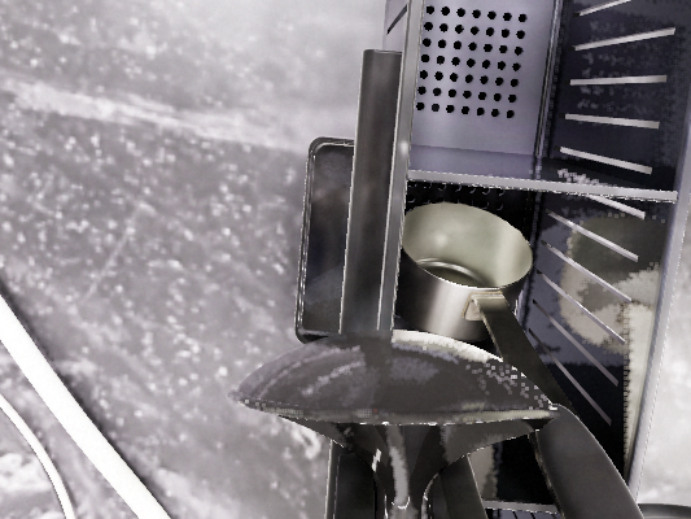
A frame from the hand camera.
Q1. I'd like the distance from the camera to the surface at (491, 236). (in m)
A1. Somewhere near 0.250 meters.

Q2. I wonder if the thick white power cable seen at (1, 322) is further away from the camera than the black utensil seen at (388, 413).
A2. Yes

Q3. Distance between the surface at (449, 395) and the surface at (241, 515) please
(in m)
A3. It's about 0.223 meters.

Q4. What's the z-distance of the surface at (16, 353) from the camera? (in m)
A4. That's 0.271 meters.

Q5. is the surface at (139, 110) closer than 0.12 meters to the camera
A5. No

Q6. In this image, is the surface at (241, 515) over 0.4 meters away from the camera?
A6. No

